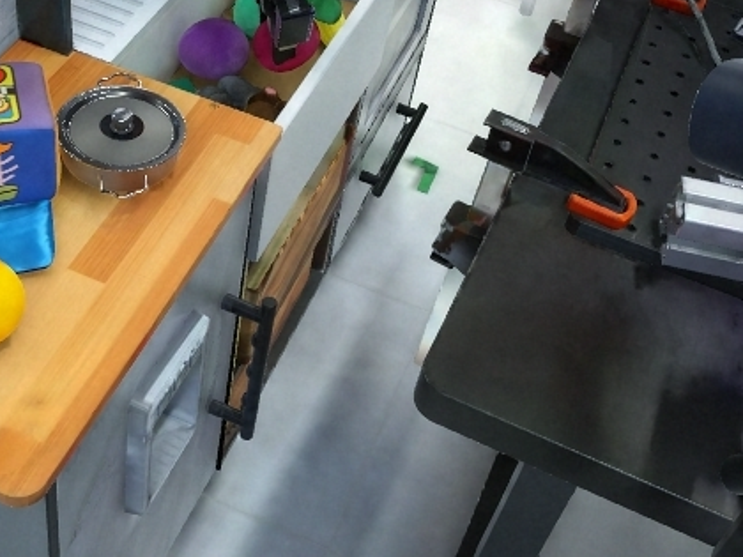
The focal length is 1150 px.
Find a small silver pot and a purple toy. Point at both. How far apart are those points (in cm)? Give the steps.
Small silver pot: pixel (85, 172), depth ≈ 86.8 cm
Purple toy: pixel (200, 46), depth ≈ 111.8 cm
Offset in the image plane ≈ 14.8 cm
Depth offset = 111.8 − 86.8 = 25.0 cm
Total distance = √(offset in the image plane² + depth offset²) = √(14.8² + 25.0²) = 29.1 cm
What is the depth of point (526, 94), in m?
1.978
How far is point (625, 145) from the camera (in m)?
0.768
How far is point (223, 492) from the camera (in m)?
1.367
